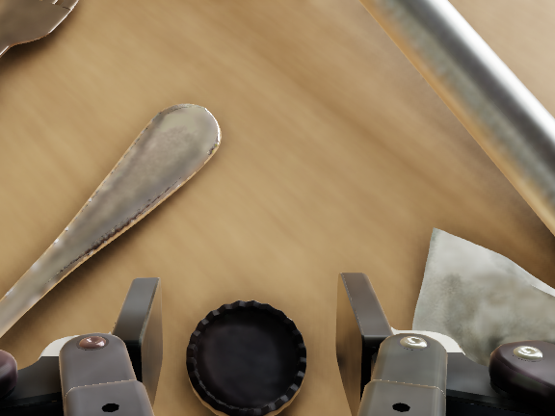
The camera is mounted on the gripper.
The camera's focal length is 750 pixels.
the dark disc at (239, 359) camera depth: 20.0 cm
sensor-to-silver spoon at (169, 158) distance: 23.3 cm
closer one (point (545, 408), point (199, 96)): Point (545, 408)
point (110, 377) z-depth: 11.9 cm
